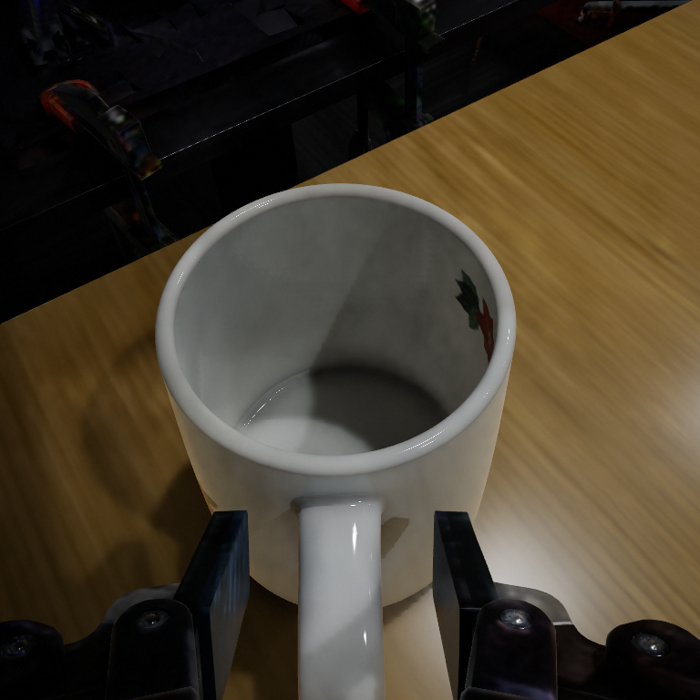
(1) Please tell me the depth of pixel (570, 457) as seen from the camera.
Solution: around 25.4 centimetres
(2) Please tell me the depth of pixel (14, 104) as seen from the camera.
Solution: around 42.0 centimetres
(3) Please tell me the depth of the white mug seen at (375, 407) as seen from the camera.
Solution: around 25.9 centimetres
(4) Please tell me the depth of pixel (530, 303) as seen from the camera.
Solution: around 29.5 centimetres
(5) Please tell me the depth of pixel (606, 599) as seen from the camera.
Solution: around 22.4 centimetres
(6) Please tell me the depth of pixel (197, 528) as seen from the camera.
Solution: around 24.1 centimetres
